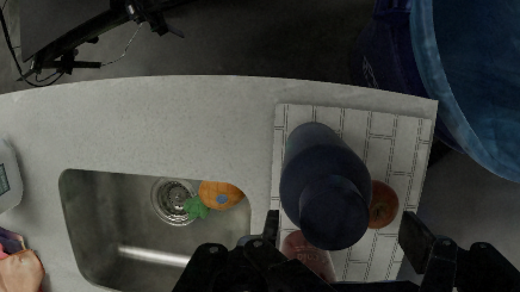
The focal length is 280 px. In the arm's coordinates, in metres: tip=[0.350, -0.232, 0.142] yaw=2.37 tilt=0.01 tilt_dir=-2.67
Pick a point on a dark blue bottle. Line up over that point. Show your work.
Dark blue bottle: pixel (314, 159)
Spot straight below the gripper: (316, 150)
Gap right in the picture ≈ -0.015 m
Gap up in the picture ≈ 0.030 m, after correcting for the viewing angle (in raw pixels, the point is below the landing spot)
Picture right, in the arm's axes = (cos(yaw), sin(yaw)) = (cos(2.37), sin(2.37)) = (-0.717, 0.697)
Picture up, in the arm's axes = (-sin(yaw), cos(yaw)) = (-0.697, -0.717)
Move = gap right * picture right + gap up * picture up = -0.015 * (-0.717, 0.697) + 0.030 * (-0.697, -0.717) = (-0.010, -0.032) m
Target = tip + move = (0.350, -0.232) + (-0.010, -0.032) = (0.340, -0.264) m
Distance to move = sqrt((-0.010)^2 + (-0.032)^2) = 0.034 m
Lined up already (within 0.02 m)? 0.034 >= 0.02, so no
